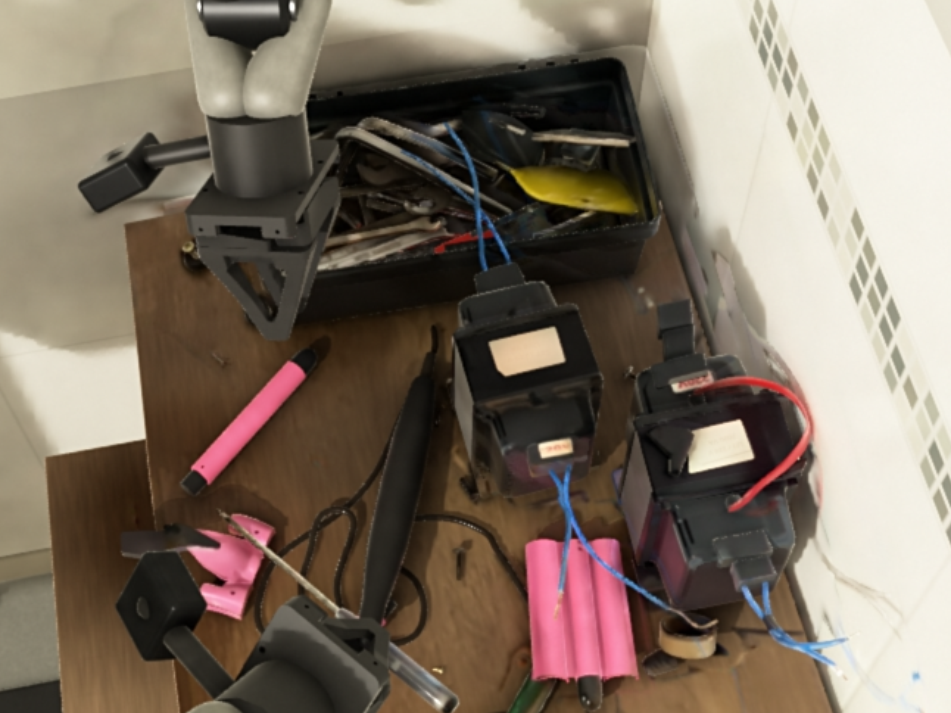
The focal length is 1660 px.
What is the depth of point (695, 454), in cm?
115.1
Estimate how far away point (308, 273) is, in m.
1.008
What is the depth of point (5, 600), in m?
1.828
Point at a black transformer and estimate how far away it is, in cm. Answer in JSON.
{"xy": [548, 401], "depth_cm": 120.4}
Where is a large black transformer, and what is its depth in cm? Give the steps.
Position in the image: (683, 536)
Opposite edges: (682, 300), (738, 600)
Apparent size = sqrt((738 - 682)**2 + (600 - 300)**2) = 305 px
Actual size ~ 22.1 cm
Depth = focal length * actual size / apparent size = 1660 * 22.1 / 305 = 120.3 cm
